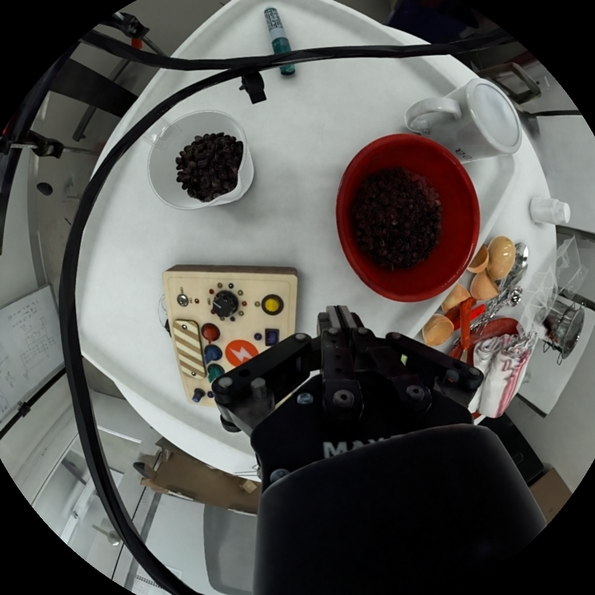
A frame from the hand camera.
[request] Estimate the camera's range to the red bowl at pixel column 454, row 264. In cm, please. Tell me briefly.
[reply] Maybe 21.3 centimetres.
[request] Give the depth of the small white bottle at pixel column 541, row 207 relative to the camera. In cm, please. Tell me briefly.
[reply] That's 19.9 centimetres.
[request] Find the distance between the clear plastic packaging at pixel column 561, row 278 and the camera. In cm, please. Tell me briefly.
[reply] Roughly 24.4 centimetres from the viewpoint.
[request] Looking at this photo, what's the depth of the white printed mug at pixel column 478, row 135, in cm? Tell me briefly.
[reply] The depth is 12.6 centimetres.
